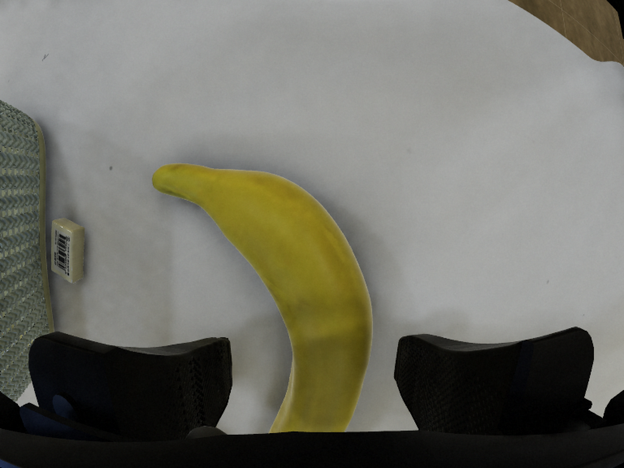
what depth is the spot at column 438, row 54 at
104 millimetres.
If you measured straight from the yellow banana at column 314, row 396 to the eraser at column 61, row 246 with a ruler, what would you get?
154 millimetres.
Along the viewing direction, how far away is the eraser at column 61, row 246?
114 millimetres.
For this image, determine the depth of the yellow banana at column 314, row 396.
98 millimetres.
